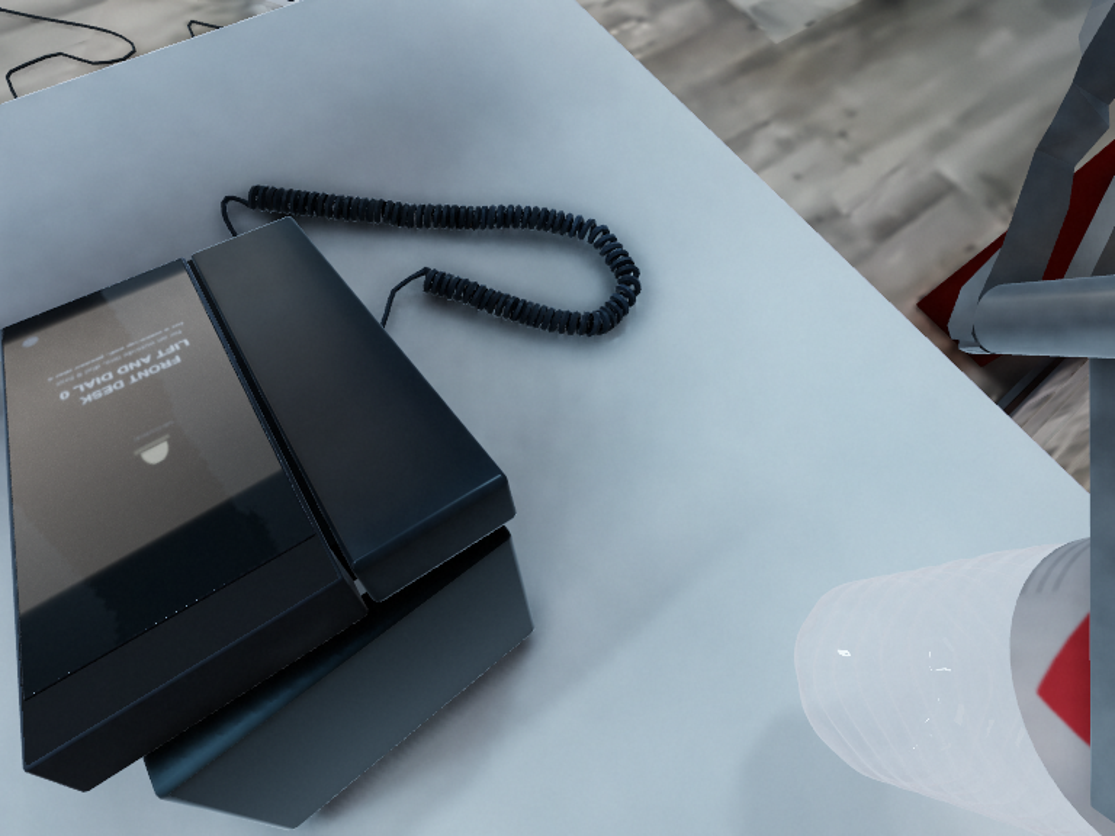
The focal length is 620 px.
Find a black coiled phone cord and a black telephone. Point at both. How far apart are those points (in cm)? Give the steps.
Black coiled phone cord: pixel (536, 312), depth ≈ 29.4 cm
Black telephone: pixel (411, 510), depth ≈ 16.2 cm
Gap in the image plane ≈ 7.9 cm
Depth gap = 29.4 - 16.2 = 13.2 cm
Straight-line distance = √(gap in the image plane² + depth gap²) = √(7.9² + 13.2²) = 15.4 cm
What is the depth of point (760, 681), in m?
0.254
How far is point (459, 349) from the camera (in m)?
0.293
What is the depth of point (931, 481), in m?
0.299
